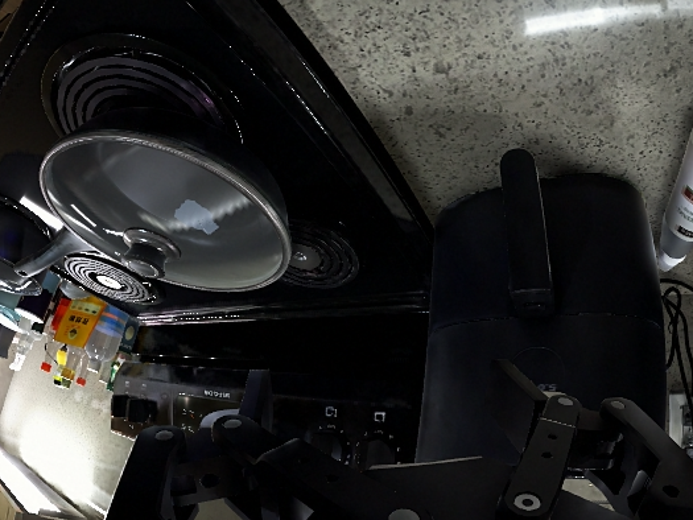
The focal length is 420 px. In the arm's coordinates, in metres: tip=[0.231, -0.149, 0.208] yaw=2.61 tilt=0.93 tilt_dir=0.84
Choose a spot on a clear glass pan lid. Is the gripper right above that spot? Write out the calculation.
Clear glass pan lid: at (182, 223)
Where the gripper would land: (417, 31)
Error right in the image ~ -0.165 m
Error up in the image ~ -0.119 m
Image right, in the arm's axes = (cos(yaw), sin(yaw)) = (cos(2.61), sin(2.61)) = (-0.862, 0.507)
Image up, in the arm's axes = (-sin(yaw), cos(yaw)) = (-0.507, -0.862)
Move = error right * image right + error up * image up = -0.165 * (-0.862, 0.507) + (-0.119) * (-0.507, -0.862) = (0.203, 0.019) m
Goal = tip + move = (0.231, -0.149) + (0.203, 0.019) = (0.434, -0.130) m
Length of the move = sqrt(0.203**2 + 0.019**2) = 0.204 m
Lined up (within 0.02 m)? 0.204 >= 0.02, so no
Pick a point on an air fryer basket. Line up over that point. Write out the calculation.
Air fryer basket: at (588, 255)
Where the gripper would land: (417, 31)
Error right in the image ~ 0.187 m
Error up in the image ~ -0.106 m
Image right, in the arm's axes = (cos(yaw), sin(yaw)) = (cos(2.61), sin(2.61)) = (-0.862, 0.507)
Image up, in the arm's axes = (-sin(yaw), cos(yaw)) = (-0.507, -0.862)
Move = error right * image right + error up * image up = 0.187 * (-0.862, 0.507) + (-0.106) * (-0.507, -0.862) = (-0.107, 0.186) m
Goal = tip + move = (0.231, -0.149) + (-0.107, 0.186) = (0.124, 0.037) m
Length of the move = sqrt((-0.107)**2 + 0.186**2) = 0.215 m
Lined up before the move (within 0.02 m)? 0.215 >= 0.02, so no
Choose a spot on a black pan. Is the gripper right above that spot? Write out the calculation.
Black pan: at (201, 130)
Where the gripper would land: (417, 31)
Error right in the image ~ -0.151 m
Error up in the image ~ -0.053 m
Image right, in the arm's axes = (cos(yaw), sin(yaw)) = (cos(2.61), sin(2.61)) = (-0.862, 0.507)
Image up, in the arm's axes = (-sin(yaw), cos(yaw)) = (-0.507, -0.862)
Move = error right * image right + error up * image up = -0.151 * (-0.862, 0.507) + (-0.053) * (-0.507, -0.862) = (0.157, -0.031) m
Goal = tip + move = (0.231, -0.149) + (0.157, -0.031) = (0.388, -0.180) m
Length of the move = sqrt(0.157**2 + (-0.031)**2) = 0.160 m
Lined up (within 0.02 m)? 0.160 >= 0.02, so no
